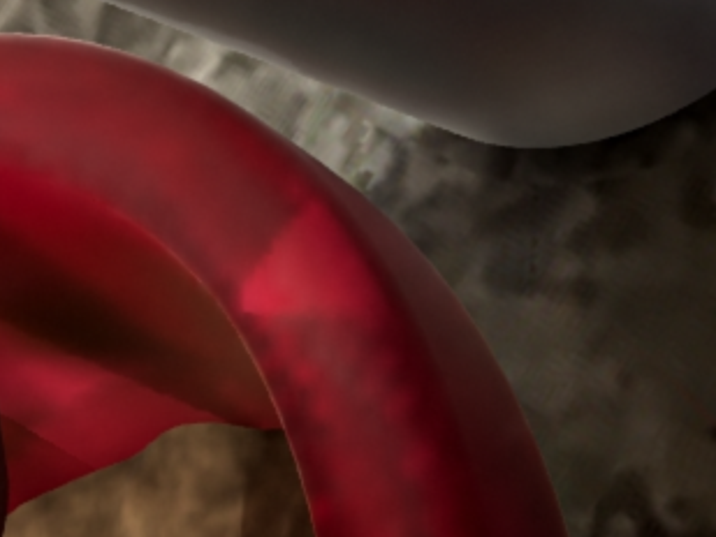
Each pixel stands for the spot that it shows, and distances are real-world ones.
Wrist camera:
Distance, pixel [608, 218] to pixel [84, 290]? Around 10.8 cm.
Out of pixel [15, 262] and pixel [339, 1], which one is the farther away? Pixel [339, 1].
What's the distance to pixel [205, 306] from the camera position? Around 17.7 cm.
